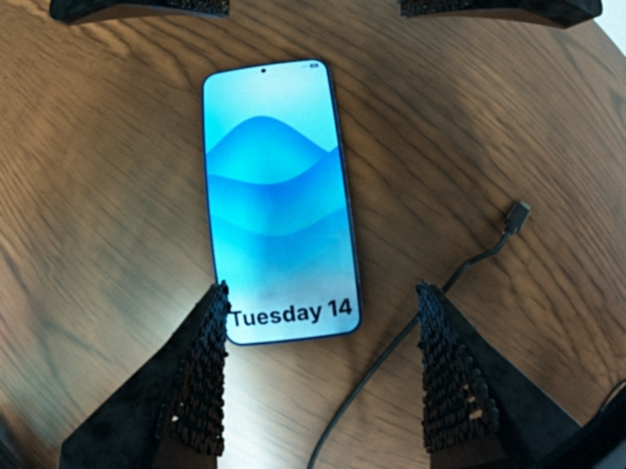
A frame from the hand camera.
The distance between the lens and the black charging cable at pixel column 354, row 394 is 15.4 cm.
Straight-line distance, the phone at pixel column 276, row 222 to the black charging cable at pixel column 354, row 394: 10.5 cm.
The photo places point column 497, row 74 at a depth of 16.9 cm.
